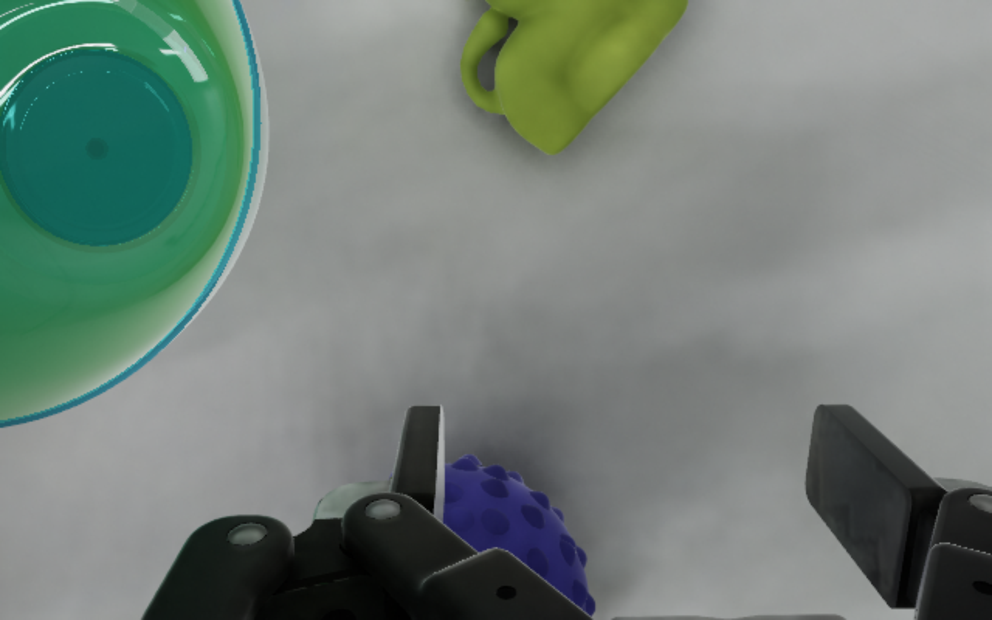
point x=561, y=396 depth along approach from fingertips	10.0 cm
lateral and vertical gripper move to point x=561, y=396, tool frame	left: 0.1 cm and down: 3.7 cm
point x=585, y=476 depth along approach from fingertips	9.3 cm
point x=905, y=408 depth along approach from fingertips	9.7 cm
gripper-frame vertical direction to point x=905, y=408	down
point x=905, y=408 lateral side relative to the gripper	right
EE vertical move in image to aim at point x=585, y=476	down
